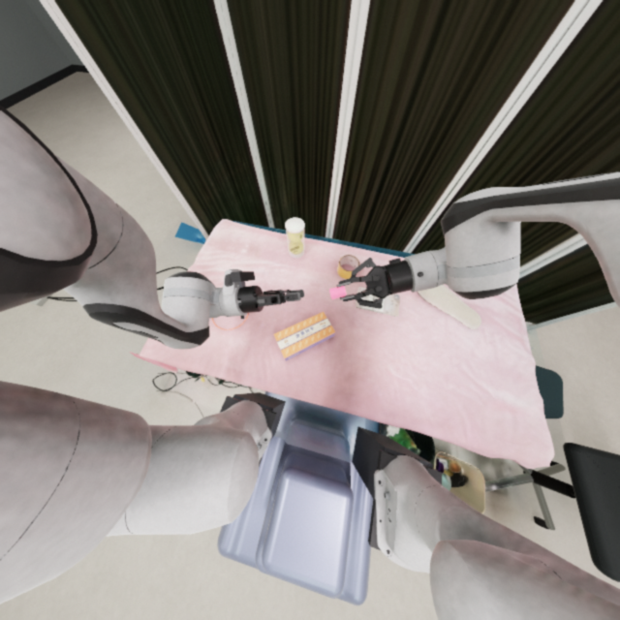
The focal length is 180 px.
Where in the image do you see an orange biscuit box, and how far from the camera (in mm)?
(300, 334), 639 mm

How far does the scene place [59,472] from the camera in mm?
107

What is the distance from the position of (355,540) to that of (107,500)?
39.74 inches

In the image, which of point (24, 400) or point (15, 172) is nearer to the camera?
point (15, 172)

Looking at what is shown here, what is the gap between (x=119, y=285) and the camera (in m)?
0.22

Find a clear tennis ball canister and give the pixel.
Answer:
(294, 249)

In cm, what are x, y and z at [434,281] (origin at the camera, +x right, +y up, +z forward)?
(27.5, 6.3, 40.2)

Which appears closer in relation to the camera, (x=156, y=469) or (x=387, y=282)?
(x=156, y=469)

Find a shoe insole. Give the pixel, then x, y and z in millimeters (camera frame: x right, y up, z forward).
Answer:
(460, 309), at (595, 2, 719)

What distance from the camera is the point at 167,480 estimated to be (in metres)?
0.21

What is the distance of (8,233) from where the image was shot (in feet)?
0.23

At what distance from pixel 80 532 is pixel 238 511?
0.511 ft

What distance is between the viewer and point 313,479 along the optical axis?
0.50 metres

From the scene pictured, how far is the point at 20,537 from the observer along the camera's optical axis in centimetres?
9.4

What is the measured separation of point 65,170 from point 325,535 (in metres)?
0.75

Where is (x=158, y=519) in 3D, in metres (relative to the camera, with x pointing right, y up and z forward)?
(-0.167, -0.231, 0.200)

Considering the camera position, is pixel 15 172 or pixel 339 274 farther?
pixel 339 274

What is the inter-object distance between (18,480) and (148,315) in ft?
0.71

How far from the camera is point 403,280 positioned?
0.42 meters

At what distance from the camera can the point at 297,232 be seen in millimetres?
713
